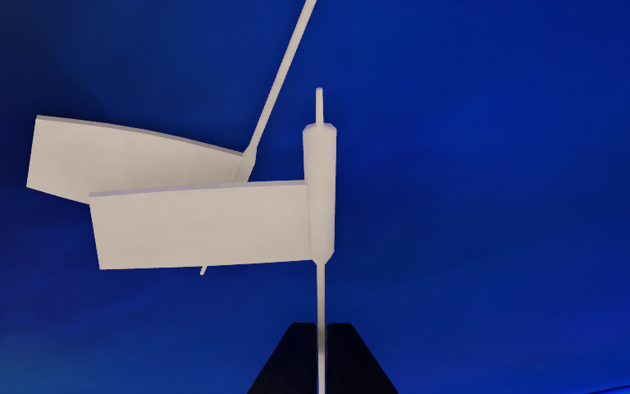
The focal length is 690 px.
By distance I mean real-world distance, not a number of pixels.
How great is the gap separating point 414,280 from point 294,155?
0.036 metres

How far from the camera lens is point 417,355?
13.7 centimetres

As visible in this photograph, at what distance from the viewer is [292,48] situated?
2.93 inches

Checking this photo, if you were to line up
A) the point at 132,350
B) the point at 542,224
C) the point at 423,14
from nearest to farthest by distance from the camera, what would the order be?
the point at 423,14 < the point at 542,224 < the point at 132,350

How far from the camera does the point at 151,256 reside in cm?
8.7

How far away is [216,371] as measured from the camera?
14.3cm

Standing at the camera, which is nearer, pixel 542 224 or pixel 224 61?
pixel 224 61

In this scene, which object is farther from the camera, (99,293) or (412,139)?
(99,293)

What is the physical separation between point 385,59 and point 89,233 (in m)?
0.054

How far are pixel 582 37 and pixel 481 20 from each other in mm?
12

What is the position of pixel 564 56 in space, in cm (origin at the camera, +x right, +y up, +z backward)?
(2.8, 1.6, -7.7)

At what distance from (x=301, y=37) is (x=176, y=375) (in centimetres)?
9.4

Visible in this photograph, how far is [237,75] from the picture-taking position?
7.9cm

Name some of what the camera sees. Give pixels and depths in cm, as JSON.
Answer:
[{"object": "white tabbed rod", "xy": [272, 218], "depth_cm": 8.2}]

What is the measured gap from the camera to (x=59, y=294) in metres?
0.118

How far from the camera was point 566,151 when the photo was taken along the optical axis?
0.293 ft

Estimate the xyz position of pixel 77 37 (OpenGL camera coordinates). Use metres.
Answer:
(-0.026, 0.017, -0.075)

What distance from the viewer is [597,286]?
0.380ft
